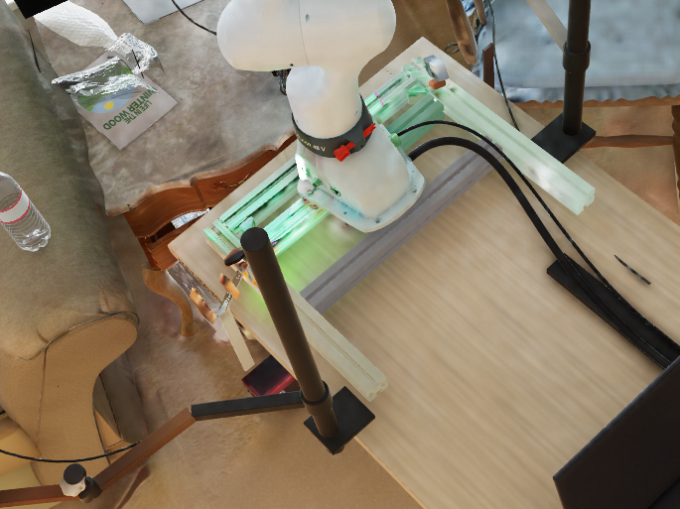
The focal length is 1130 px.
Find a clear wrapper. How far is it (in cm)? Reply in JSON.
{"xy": [112, 88], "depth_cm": 229.5}
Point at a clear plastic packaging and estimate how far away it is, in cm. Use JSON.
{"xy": [133, 55], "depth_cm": 232.4}
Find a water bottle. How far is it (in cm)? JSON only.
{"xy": [12, 204], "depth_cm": 190.9}
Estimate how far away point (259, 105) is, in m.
2.27
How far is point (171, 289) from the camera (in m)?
2.49
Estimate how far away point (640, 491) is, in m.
1.54
